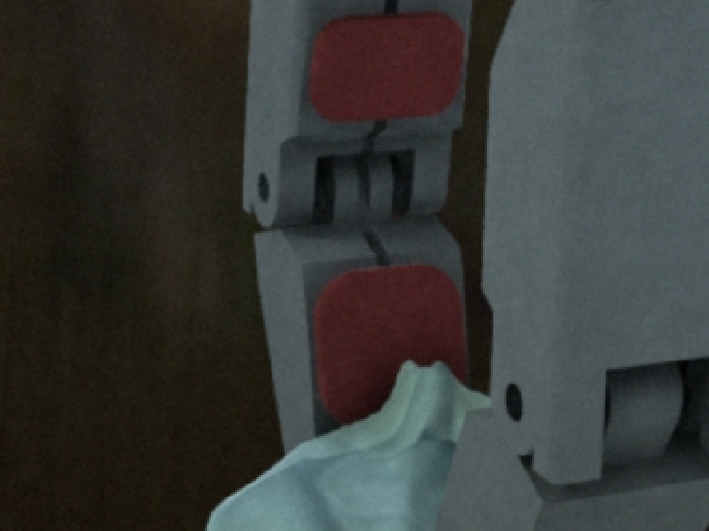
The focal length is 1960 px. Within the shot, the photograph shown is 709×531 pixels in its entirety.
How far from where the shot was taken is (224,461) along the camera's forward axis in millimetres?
1423

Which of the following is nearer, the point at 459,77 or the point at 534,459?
the point at 534,459

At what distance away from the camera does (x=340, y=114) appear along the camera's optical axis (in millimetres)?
374

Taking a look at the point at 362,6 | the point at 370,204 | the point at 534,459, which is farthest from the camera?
the point at 370,204

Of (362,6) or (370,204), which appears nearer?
(362,6)

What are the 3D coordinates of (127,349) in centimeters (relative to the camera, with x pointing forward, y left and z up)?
(142.7, 16.4, -6.1)

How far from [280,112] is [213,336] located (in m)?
1.034

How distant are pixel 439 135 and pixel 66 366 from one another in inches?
42.50

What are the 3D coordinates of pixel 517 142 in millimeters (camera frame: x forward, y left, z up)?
(288, -24, 18)

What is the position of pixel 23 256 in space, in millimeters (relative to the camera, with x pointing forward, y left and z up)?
(1436, 242, 7)

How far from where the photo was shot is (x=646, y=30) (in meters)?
0.272

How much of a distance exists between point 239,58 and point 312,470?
1013 mm

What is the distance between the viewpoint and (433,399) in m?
0.365

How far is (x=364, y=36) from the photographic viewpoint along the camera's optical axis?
1.208 feet

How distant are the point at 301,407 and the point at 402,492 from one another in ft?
0.124

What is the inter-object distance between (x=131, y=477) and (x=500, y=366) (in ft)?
3.836

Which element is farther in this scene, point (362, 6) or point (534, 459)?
point (362, 6)

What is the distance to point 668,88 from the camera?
0.276 meters

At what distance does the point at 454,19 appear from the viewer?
37.5 centimetres

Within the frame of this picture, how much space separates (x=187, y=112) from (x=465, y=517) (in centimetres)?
107.5

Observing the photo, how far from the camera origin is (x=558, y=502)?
296 mm

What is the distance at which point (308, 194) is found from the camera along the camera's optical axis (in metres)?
0.387

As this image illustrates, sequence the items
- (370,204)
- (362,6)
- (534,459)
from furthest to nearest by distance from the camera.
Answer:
(370,204) > (362,6) > (534,459)
